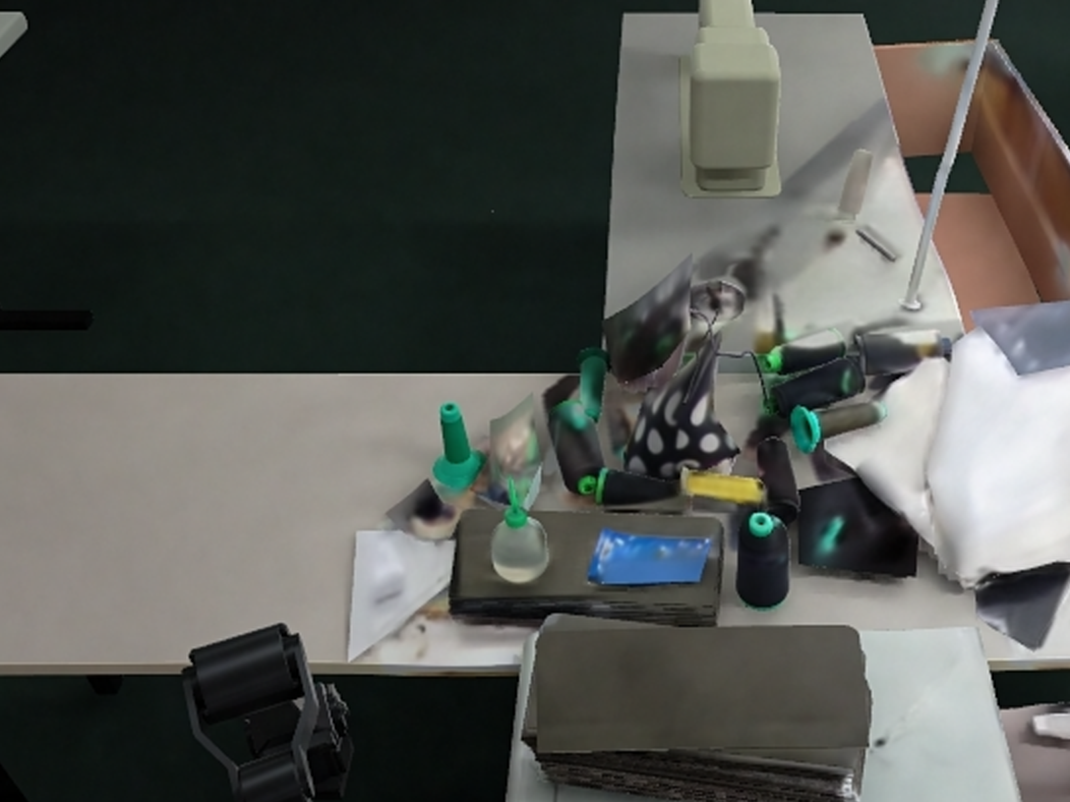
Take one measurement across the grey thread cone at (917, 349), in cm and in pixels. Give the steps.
Real size: about 13.7 cm
Endpoints: (859, 355), (951, 346)
Size in the image = sqrt((951 - 859)^2 + (355 - 346)^2) = 92 px
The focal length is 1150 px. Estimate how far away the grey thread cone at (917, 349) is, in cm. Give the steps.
Distance from the camera = focal length * real size / size in the image = 1150 * 13.7 / 92 = 171.2 cm
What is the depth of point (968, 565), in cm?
138.8
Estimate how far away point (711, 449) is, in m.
1.49
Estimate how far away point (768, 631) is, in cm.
118.1
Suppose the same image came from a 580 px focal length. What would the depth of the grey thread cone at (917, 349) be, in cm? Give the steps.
Distance from the camera = focal length * real size / size in the image = 580 * 13.7 / 92 = 86.4 cm
